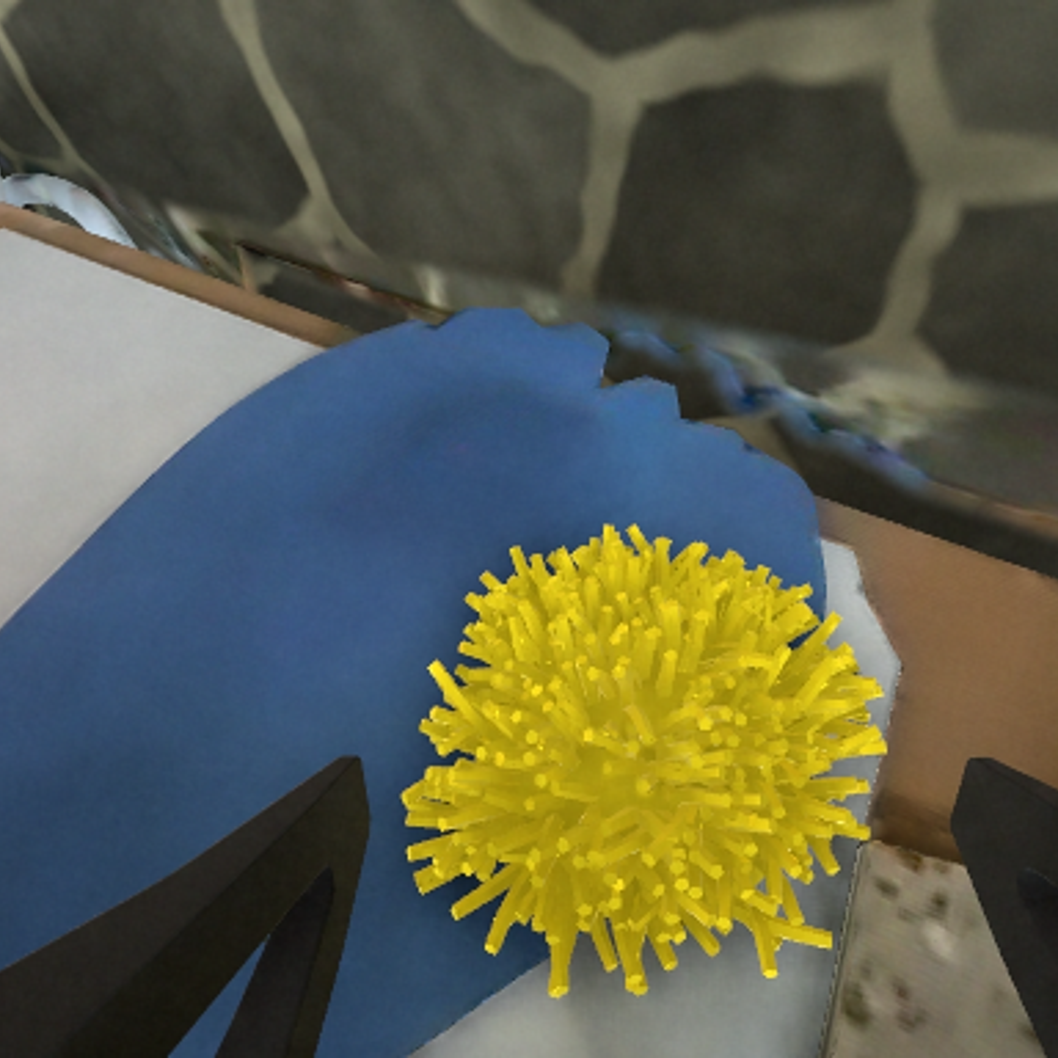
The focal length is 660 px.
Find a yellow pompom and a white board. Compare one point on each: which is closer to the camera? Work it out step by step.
Yellow pompom: at (676, 750), depth ≈ 12.2 cm
White board: at (12, 409), depth ≈ 22.7 cm
Compare the depths: 12.2 < 22.7
Closer: yellow pompom
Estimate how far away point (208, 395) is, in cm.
23.1
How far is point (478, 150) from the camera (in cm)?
32.4
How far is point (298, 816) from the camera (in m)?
0.076
